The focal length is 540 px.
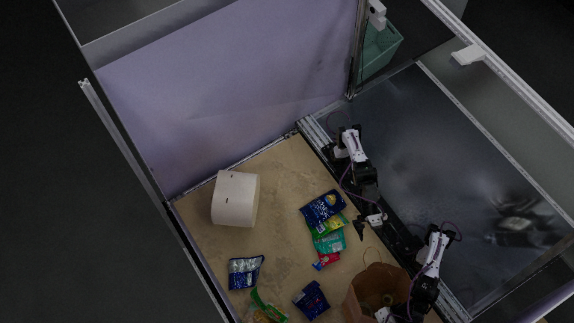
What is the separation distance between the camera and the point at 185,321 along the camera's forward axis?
117.75 inches

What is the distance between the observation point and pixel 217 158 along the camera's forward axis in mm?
2516

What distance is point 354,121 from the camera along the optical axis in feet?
8.776

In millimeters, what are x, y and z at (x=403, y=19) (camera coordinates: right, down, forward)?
(653, -795, 2991)

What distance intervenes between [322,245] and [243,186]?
445 millimetres

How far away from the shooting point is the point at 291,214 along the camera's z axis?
2460mm

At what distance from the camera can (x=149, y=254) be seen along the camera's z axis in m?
3.176

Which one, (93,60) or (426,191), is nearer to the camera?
(93,60)

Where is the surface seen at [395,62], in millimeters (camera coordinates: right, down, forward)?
(579, -527, 2852)

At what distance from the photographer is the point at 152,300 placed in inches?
120.05

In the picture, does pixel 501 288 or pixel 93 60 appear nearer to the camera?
pixel 93 60

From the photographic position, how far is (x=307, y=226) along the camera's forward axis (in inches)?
95.64

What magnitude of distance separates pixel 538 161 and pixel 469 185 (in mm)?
392

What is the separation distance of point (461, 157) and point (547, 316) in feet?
3.725

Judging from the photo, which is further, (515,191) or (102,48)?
(515,191)

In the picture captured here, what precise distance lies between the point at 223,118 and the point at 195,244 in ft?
1.934

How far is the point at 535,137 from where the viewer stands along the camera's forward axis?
2.656 metres
